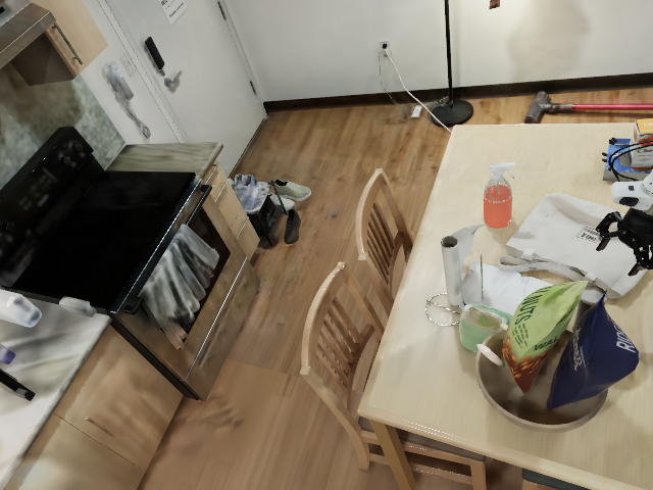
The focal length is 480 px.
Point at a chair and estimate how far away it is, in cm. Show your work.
Location: (311, 330)
Edges: (338, 262), (345, 429)
Span in pixels = √((345 − 338)² + (429 − 262)²) = 167 px
True span ≈ 55.9 cm
Distance from the camera = focal length × true span / span in pixels = 480 × 55.9 / 167 = 160.7 cm
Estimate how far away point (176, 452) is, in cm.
231.2
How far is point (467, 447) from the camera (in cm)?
122.4
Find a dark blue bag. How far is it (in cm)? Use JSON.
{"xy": [597, 364], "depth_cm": 101.1}
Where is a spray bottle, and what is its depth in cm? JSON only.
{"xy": [495, 194], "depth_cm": 151.0}
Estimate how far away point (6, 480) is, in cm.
154.5
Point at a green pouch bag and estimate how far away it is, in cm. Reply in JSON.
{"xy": [525, 345], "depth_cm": 111.6}
